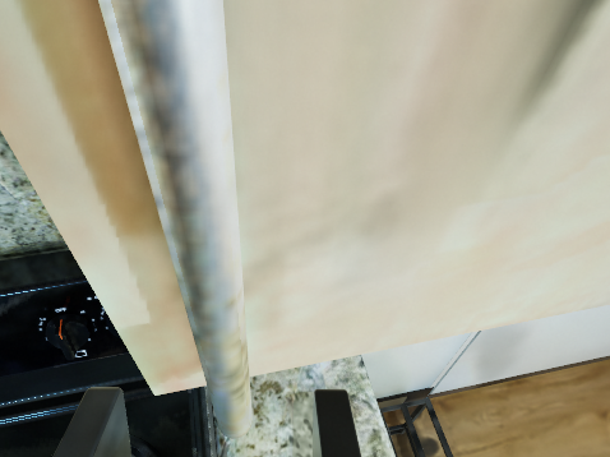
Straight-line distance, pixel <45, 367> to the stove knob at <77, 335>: 3.5 inches.
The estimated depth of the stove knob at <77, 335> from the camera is 21.1 inches.
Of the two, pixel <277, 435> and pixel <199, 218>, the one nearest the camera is pixel <199, 218>.
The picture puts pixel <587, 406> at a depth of 67.4 inches.
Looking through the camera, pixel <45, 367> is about 22.6 inches away.
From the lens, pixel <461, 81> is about 4.0 inches away.
